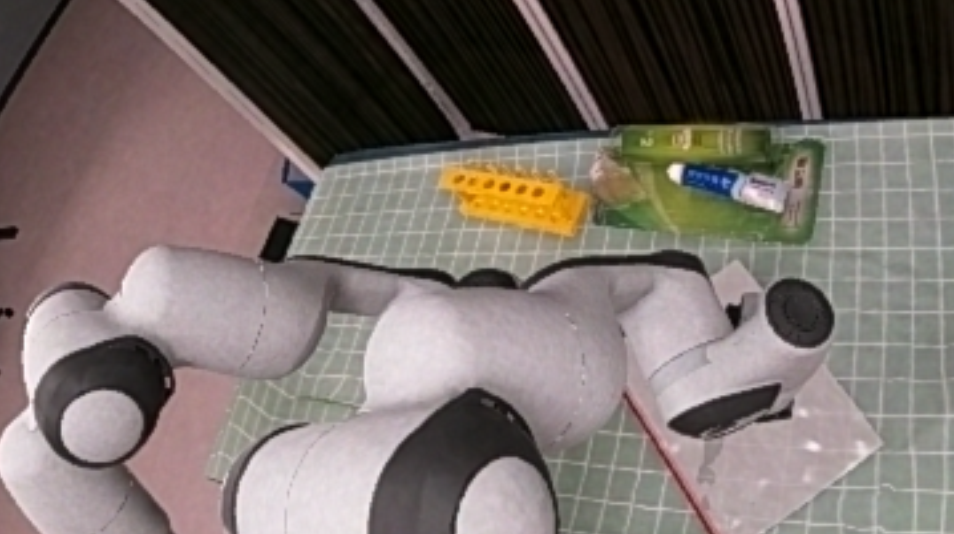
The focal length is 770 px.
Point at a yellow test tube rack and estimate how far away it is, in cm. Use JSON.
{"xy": [546, 203], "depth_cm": 113.3}
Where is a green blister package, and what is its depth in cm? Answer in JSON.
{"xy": [652, 203], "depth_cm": 109.2}
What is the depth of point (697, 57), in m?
1.396
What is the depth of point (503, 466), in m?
0.333
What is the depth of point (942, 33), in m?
0.935
